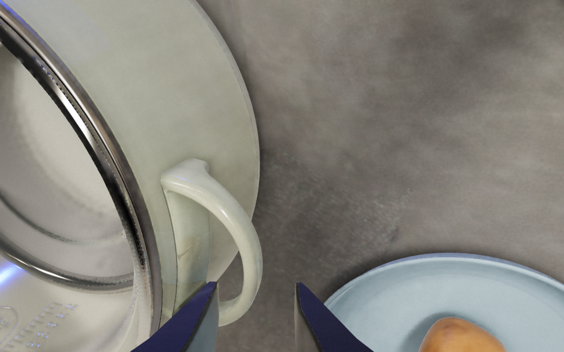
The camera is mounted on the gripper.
- How far off is pixel column 560, row 104 from whoever took this picture?
Options: 0.032 m | 0.064 m | 0.254 m | 0.127 m
- 0.254 m
- So how far away from us is pixel column 245, row 315 in this picture?
Options: 0.178 m | 0.374 m
- 0.374 m
- distance camera pixel column 305, row 338
Options: 0.132 m | 0.228 m
- 0.132 m
- Work out how far pixel column 563, row 191 is from the camera's viewpoint.
Options: 0.271 m | 0.894 m | 0.149 m | 0.492 m
- 0.271 m
- Compare the depth of pixel column 307, row 58 and pixel column 222, row 189. Which is farther?
Options: pixel column 222, row 189 | pixel column 307, row 58
- pixel column 307, row 58
- Not the pixel distance, the real one: how far is pixel column 341, row 255 from pixel column 307, row 58?
Options: 0.127 m | 0.220 m | 0.383 m
- 0.127 m
- Guess how far pixel column 341, row 255 is from the lens.
Options: 0.512 m | 1.245 m | 0.328 m | 0.798 m
- 0.328 m
